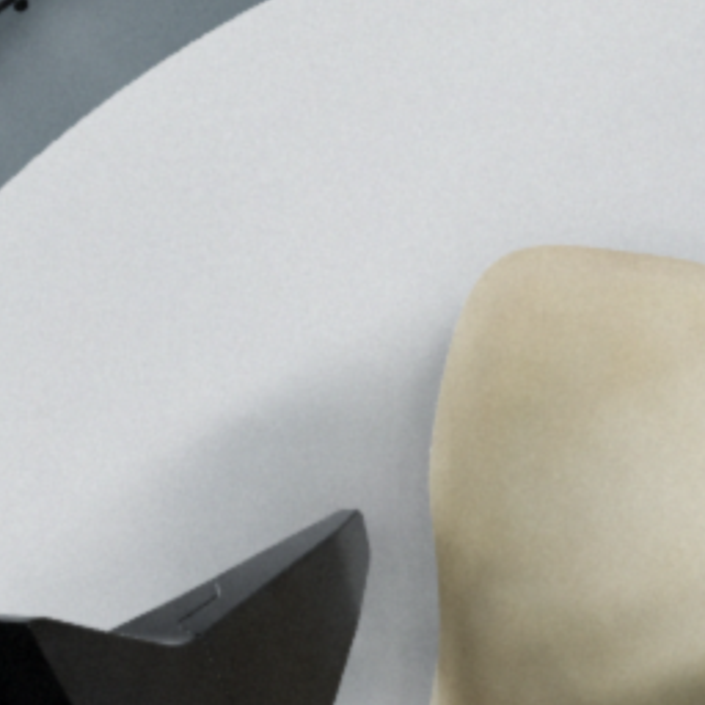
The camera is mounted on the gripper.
- depth order the bread located at <609, 392> vs the point at <318, 196> - farther: The point at <318, 196>.
- the point at <430, 667> camera range: 117 mm.
- the point at <103, 576> distance from the bread located at <609, 392>: 136 mm.
